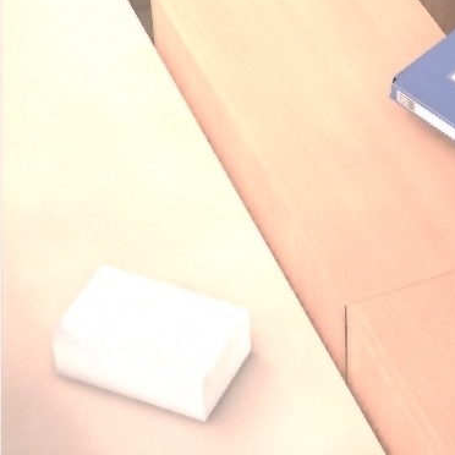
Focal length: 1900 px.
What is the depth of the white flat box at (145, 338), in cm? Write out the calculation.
Physical size ~ 26.9 cm
Opposite edges: (66, 313), (238, 369)
Apparent size = sqrt((238 - 66)**2 + (369 - 313)**2) = 181 px
Distance = focal length * physical size / apparent size = 1900 * 26.9 / 181 = 282.4 cm
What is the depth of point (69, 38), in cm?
348.2
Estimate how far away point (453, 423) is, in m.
2.614
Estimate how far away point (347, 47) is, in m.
3.249
